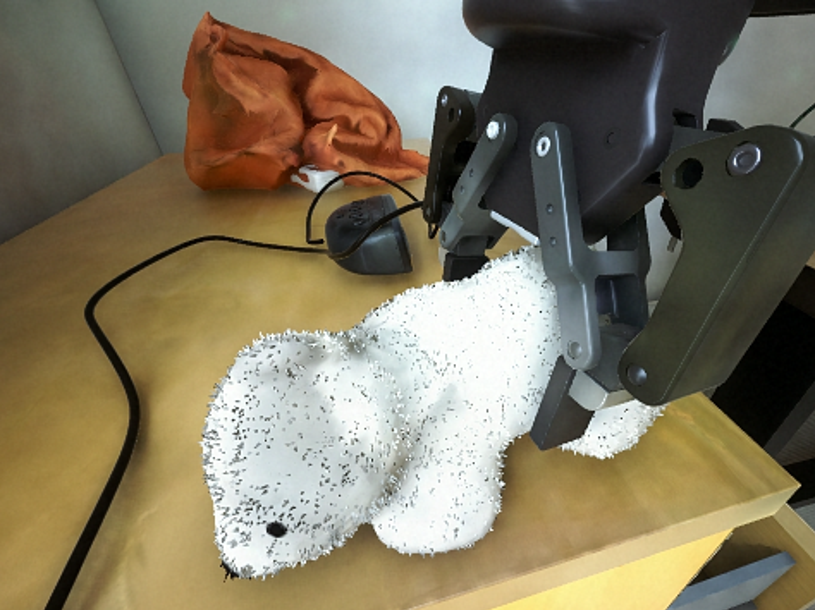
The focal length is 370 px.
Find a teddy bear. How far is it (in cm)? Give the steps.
Pixel: (418, 433)
Edges: (354, 326), (430, 554)
Span in pixels = sqrt((430 - 354)^2 + (554 - 326)^2) = 240 px
Physical span: about 8.1 cm
Depth = focal length * physical span / span in pixels = 370 * 8.1 / 240 = 12.5 cm
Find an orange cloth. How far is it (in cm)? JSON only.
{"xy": [263, 128], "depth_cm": 44.4}
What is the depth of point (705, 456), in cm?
15.9
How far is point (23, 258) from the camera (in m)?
0.33
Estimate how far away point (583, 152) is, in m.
0.10
